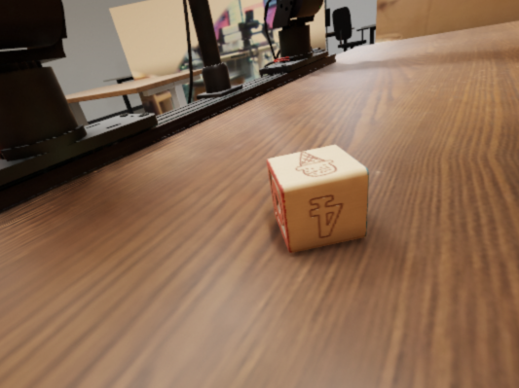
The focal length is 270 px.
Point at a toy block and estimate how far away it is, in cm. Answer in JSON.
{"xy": [327, 178], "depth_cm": 9.1}
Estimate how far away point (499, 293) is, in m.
0.08
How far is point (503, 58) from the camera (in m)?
0.35
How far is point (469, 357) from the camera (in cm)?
6.4
